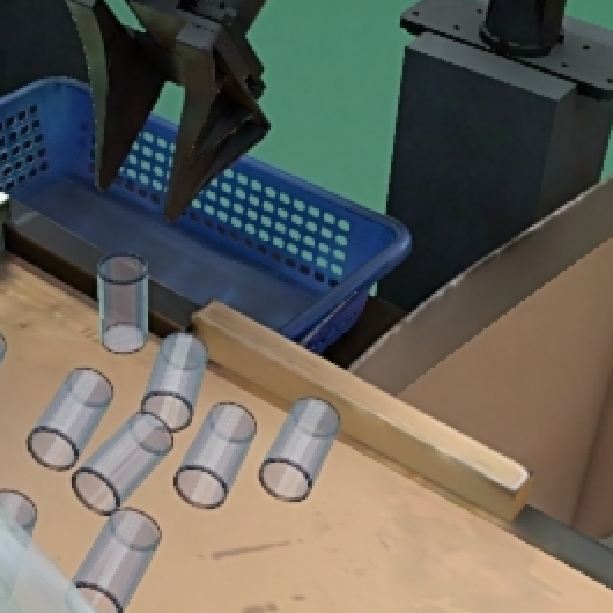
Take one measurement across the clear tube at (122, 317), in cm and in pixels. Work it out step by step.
True size ≈ 6.1 cm
Opposite edges: (122, 252), (122, 353)
Apparent size = 353 − 252 = 101 px
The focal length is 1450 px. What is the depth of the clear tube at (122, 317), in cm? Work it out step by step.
Distance = focal length × true size ÷ apparent size = 1450 × 6.1 ÷ 101 = 87.6 cm
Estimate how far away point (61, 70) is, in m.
1.612
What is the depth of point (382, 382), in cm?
100.5
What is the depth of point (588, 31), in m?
1.233
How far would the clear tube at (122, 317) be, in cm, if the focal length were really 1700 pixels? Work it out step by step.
Distance = focal length × true size ÷ apparent size = 1700 × 6.1 ÷ 101 = 102.7 cm
